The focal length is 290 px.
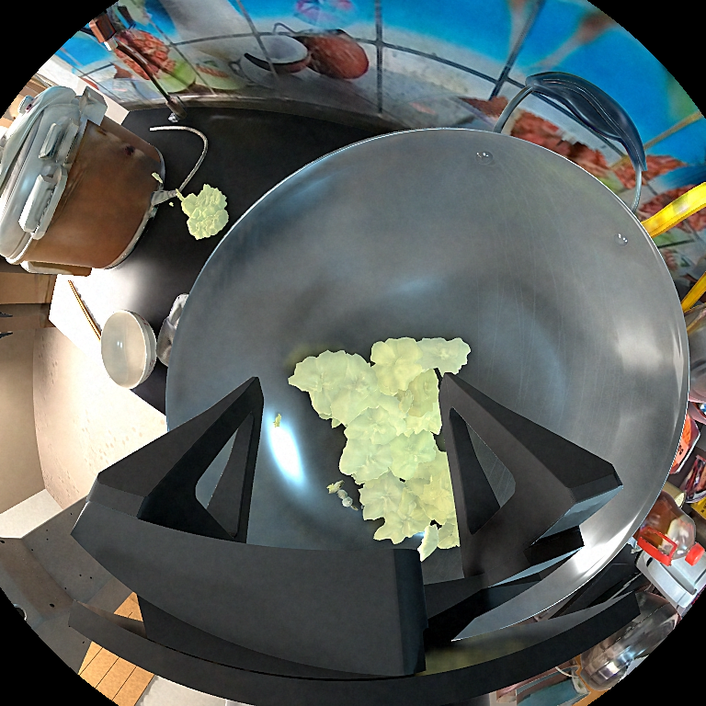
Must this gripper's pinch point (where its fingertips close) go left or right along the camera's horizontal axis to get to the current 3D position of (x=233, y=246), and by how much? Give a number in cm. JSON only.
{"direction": "left", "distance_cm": 5.9}

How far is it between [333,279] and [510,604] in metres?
0.29

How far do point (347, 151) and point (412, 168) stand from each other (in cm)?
4.1

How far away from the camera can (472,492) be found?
90mm

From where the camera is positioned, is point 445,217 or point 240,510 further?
point 445,217

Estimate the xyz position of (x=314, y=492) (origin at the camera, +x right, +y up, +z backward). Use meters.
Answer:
(-0.031, -0.114, -0.219)

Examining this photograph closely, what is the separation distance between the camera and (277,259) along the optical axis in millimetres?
159

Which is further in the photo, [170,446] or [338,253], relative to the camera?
[338,253]

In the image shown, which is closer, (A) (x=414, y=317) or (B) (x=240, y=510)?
(B) (x=240, y=510)

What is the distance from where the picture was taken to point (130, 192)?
310mm

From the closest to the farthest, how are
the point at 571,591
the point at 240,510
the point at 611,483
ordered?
the point at 611,483
the point at 240,510
the point at 571,591

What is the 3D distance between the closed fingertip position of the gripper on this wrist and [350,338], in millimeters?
100

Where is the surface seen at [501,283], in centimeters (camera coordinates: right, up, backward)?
(10.8, 5.0, -18.9)

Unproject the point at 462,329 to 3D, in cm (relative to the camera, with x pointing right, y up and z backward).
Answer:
(8.5, 1.8, -21.3)

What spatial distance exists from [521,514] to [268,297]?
16.7 cm

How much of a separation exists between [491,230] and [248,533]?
270mm

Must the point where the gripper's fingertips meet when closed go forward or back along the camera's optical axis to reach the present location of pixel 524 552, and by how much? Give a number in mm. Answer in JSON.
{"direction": "back", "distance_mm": 67}

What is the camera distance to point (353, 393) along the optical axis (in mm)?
206

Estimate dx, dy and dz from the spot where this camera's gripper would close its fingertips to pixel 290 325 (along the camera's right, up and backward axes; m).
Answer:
(-0.041, 0.032, -0.076)

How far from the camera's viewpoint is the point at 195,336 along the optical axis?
0.14 m

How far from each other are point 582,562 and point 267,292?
1.034ft

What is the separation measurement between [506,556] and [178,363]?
16.6 centimetres

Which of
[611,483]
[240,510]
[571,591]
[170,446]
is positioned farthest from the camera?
[571,591]

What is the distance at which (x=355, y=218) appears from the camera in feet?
0.52

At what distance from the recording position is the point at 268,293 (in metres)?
0.17

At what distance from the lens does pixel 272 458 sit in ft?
0.68

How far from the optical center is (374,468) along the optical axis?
0.700 feet
